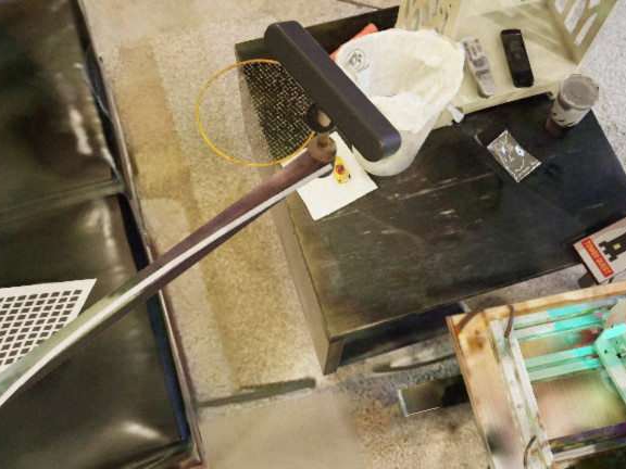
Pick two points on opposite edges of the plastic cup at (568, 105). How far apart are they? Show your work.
Real size: about 7.8 cm
Edges: (554, 101), (587, 112)
Size in pixels = sqrt((587 - 554)^2 + (112 - 101)^2) = 35 px
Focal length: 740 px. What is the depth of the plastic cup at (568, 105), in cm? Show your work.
Depth = focal length * real size / size in pixels = 740 * 7.8 / 35 = 164.9 cm
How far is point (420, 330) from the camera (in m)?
2.012
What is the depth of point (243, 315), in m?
2.018
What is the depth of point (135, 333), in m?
1.604
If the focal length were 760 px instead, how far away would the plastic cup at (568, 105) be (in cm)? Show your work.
Depth = focal length * real size / size in pixels = 760 * 7.8 / 35 = 169.4 cm
